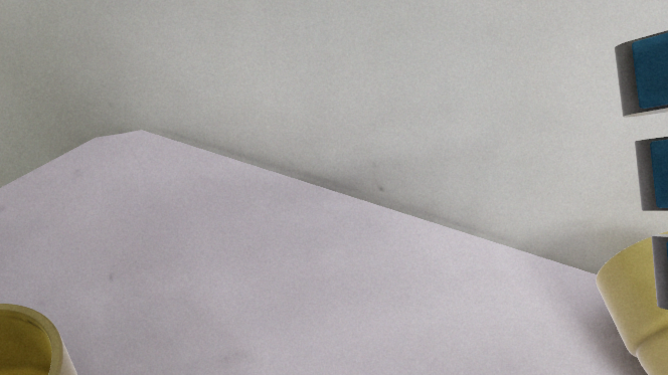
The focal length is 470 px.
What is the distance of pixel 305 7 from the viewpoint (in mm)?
350

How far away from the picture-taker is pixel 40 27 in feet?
1.616

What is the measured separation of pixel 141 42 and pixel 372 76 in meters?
0.235

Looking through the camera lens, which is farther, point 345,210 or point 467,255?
point 345,210

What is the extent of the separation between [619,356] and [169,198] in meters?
0.357

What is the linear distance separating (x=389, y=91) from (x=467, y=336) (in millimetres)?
184

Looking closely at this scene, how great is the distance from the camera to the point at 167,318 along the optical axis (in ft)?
1.009

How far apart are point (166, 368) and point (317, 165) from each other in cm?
21.2

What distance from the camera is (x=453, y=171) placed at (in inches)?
14.53

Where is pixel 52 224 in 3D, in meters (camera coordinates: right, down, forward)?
(-0.222, 0.029, 0.375)

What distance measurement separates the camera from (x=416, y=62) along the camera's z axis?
1.098 ft

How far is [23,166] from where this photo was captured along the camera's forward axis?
66.0cm

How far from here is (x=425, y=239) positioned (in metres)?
0.379

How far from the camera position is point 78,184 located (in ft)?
1.376

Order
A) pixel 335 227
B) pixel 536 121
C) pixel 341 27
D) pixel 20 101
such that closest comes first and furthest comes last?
pixel 536 121 < pixel 341 27 < pixel 335 227 < pixel 20 101

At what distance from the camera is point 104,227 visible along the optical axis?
37.5 centimetres

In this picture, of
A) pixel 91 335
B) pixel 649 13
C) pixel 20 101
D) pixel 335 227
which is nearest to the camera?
pixel 649 13

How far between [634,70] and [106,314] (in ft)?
1.038

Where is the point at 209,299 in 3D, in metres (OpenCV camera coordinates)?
(-0.084, 0.076, 0.322)

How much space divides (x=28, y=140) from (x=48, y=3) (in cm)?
22.5

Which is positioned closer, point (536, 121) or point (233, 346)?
point (233, 346)

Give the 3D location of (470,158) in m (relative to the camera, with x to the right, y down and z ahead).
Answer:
(0.106, -0.023, 0.356)

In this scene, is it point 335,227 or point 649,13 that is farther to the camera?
point 335,227
